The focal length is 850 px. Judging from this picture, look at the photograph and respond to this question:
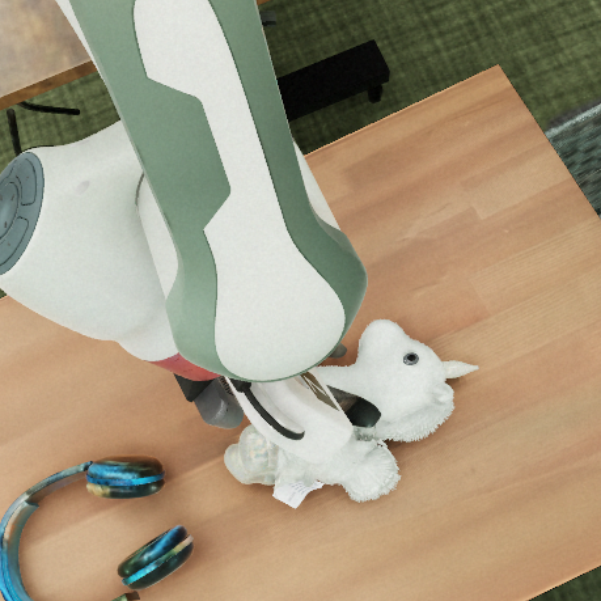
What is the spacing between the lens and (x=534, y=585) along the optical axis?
0.689 meters

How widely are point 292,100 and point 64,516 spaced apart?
0.731 metres

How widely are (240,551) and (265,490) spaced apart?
5.6cm

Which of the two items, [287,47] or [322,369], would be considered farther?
[287,47]

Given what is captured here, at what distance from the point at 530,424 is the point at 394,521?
14.3 cm

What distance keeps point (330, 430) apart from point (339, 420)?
0.036ft

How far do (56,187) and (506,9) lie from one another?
3.768 ft

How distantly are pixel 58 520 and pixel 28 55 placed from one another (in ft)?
1.363

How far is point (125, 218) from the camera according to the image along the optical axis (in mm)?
455

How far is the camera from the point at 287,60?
1.407 m

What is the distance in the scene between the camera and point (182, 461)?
2.448ft

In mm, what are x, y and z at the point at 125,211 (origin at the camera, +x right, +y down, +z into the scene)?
(-95, -48, 453)

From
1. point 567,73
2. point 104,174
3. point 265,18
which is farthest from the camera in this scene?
point 567,73

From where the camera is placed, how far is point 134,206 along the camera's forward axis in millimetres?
455

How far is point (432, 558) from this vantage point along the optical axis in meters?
0.703

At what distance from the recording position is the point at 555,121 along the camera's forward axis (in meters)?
1.328

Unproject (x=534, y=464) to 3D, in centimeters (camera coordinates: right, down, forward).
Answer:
(19.7, 13.8, 72.0)

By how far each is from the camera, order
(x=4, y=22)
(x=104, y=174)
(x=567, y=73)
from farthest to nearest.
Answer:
(x=567, y=73)
(x=4, y=22)
(x=104, y=174)

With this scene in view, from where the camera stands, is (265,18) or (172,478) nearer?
(265,18)

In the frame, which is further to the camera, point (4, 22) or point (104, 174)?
point (4, 22)

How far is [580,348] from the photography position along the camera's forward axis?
0.747 m

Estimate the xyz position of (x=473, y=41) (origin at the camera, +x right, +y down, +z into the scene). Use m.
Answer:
(0.278, -0.417, 1.386)

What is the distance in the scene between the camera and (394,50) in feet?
4.573
